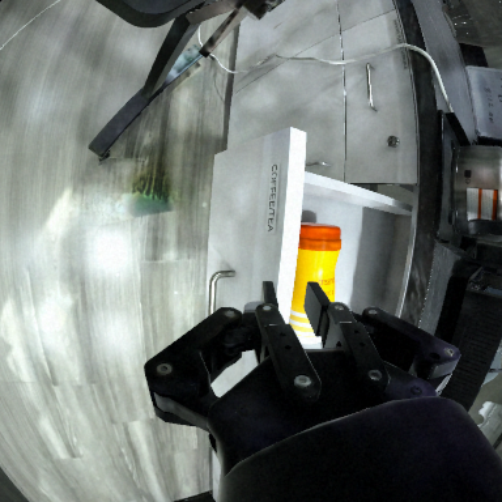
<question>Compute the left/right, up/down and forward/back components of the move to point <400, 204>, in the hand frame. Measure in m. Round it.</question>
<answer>right by 0.24 meters; up by 0.05 meters; forward by 0.23 meters</answer>
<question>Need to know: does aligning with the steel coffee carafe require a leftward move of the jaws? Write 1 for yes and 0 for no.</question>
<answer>0</answer>
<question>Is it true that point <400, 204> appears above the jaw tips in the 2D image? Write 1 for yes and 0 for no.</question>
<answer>1</answer>
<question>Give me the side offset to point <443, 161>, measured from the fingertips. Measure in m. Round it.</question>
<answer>right by 0.26 meters</answer>
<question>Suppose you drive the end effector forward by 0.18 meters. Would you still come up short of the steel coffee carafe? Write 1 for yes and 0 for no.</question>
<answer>0</answer>
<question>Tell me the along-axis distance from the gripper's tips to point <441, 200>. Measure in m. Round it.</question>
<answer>0.13 meters</answer>
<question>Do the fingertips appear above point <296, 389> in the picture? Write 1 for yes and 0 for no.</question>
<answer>1</answer>
